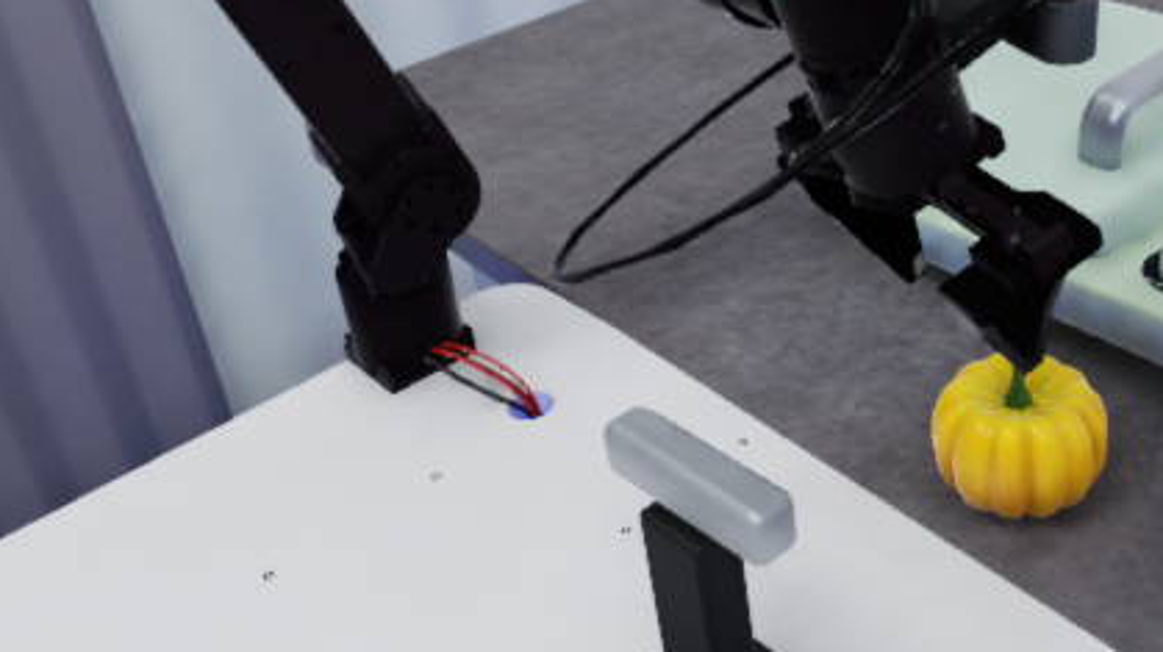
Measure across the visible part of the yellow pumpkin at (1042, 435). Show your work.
Real size ≈ 7.9 cm
Endpoints: (932, 435), (1107, 435)
Size in the image = 1107 - 932 = 175 px
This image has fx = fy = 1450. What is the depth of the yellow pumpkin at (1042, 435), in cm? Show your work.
Depth = focal length * real size / size in the image = 1450 * 7.9 / 175 = 65.5 cm
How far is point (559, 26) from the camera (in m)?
1.246
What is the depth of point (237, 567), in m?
0.684
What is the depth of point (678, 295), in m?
0.858
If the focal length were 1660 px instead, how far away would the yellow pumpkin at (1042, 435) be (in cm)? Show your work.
Depth = focal length * real size / size in the image = 1660 * 7.9 / 175 = 74.9 cm
